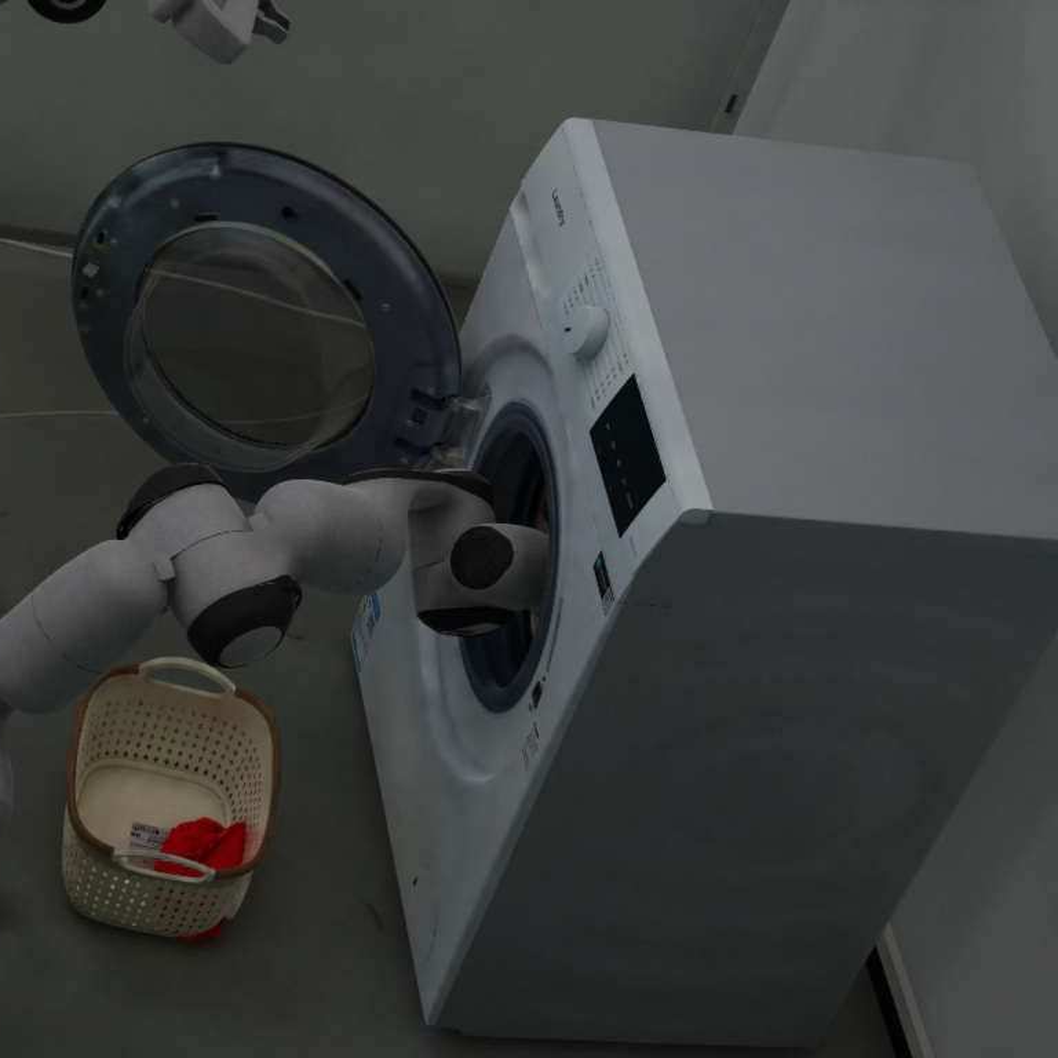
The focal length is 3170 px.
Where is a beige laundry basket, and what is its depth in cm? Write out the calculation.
Pixel: (126, 835)
Edges: (162, 935), (182, 657)
Size in pixels = sqrt((182 - 162)**2 + (935 - 657)**2) = 279 px
Physical size ~ 32.2 cm
Distance from the camera = focal length * physical size / size in pixels = 3170 * 32.2 / 279 = 365.9 cm
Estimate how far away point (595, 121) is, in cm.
340.4
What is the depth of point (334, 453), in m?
3.636
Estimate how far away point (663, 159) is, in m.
3.386
